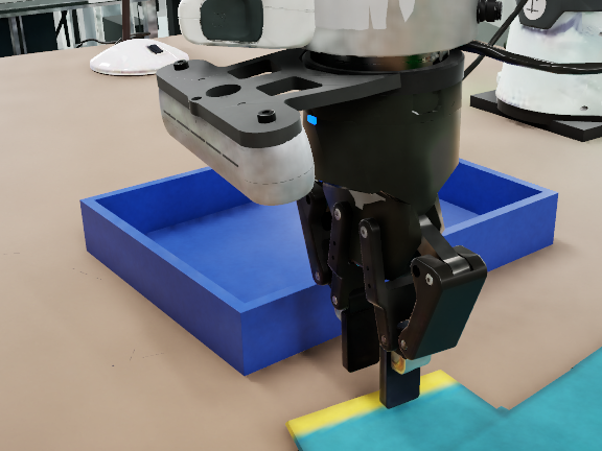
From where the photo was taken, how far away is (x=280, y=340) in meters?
0.51

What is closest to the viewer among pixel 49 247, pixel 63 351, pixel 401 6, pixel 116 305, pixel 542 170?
pixel 401 6

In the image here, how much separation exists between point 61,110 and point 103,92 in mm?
84

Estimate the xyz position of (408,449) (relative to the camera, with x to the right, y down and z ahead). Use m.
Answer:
(0.054, 0.113, 0.434)

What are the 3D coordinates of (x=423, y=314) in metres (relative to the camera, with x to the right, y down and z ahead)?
(0.055, 0.040, 0.387)

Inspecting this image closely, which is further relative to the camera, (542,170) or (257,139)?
(542,170)

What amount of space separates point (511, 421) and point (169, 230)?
0.34 metres

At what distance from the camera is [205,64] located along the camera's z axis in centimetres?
40.4

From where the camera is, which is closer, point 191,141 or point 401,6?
point 401,6

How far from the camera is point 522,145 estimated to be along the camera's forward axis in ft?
2.87

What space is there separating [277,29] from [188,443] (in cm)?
22.0

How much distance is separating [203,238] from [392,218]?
0.988 feet

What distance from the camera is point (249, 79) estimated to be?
374 mm

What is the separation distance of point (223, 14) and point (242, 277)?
0.886ft

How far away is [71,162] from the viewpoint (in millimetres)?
856

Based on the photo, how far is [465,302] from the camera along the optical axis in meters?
0.39

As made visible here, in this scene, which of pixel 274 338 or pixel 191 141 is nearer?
pixel 191 141

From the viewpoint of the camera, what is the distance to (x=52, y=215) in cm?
73.3

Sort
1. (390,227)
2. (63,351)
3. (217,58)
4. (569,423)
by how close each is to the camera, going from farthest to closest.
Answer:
1. (217,58)
2. (63,351)
3. (569,423)
4. (390,227)

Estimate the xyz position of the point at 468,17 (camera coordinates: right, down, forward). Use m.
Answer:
(0.071, -0.088, 0.362)

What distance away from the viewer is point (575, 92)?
35.18 inches

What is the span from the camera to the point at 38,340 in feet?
1.80

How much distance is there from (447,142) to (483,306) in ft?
0.71
